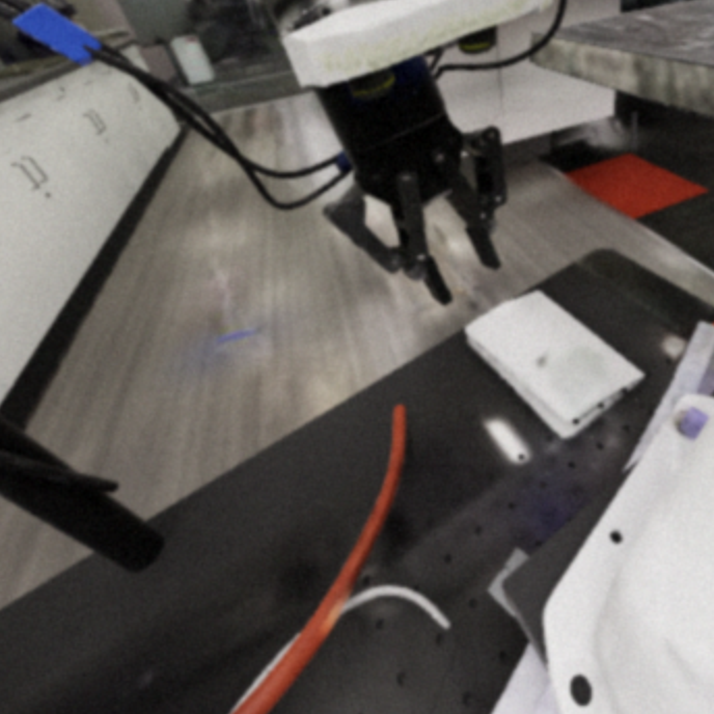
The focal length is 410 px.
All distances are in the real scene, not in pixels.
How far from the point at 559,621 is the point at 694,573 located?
80 millimetres

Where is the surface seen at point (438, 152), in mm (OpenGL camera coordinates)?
(57, 140, -242)

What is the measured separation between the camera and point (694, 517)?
135 mm

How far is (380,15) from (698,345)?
1.024 ft

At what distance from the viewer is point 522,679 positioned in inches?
8.52

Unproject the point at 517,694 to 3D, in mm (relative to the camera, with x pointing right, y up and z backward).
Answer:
(80, -138, -215)

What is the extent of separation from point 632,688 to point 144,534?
0.327 m

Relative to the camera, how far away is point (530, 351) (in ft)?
1.193

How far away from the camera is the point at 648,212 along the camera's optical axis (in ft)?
5.068

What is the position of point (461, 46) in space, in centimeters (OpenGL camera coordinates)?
(5.2, 15.9, -16.5)

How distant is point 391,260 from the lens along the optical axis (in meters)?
0.272

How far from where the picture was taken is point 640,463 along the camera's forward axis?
21.3 cm

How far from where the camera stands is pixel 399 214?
285 millimetres

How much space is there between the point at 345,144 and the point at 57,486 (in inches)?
10.26

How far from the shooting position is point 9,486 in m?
0.312

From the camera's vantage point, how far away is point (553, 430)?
0.331 metres

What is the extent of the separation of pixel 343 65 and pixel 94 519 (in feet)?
1.056
